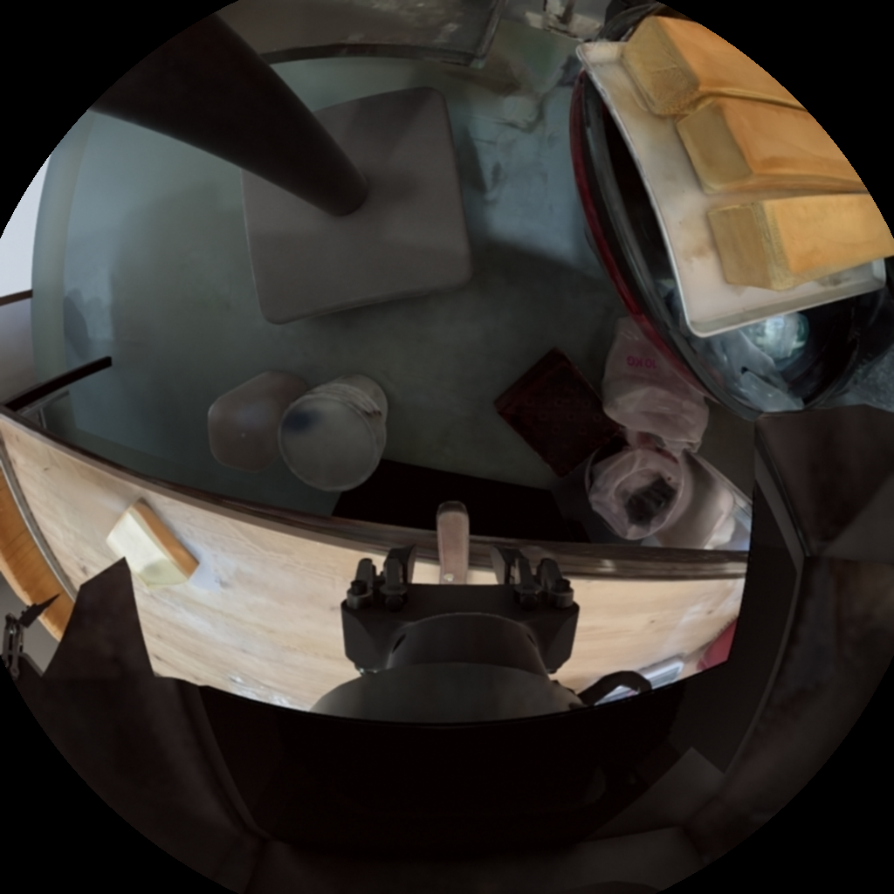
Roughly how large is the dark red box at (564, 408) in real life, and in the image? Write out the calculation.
Physical size ≈ 28.8 cm
Edges: (526, 443), (590, 385)
Size in pixels = √((590 − 526)² + (443 − 385)²) = 86 px
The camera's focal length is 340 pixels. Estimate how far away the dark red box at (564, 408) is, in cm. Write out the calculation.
Depth = focal length × physical size / size in pixels = 340 × 28.8 / 86 = 113.9 cm
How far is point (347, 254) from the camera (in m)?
0.70
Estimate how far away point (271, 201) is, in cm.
62.4
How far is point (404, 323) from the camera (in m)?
1.02
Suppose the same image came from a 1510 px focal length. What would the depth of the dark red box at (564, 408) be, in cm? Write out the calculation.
Depth = focal length × physical size / size in pixels = 1510 × 28.8 / 86 = 505.7 cm
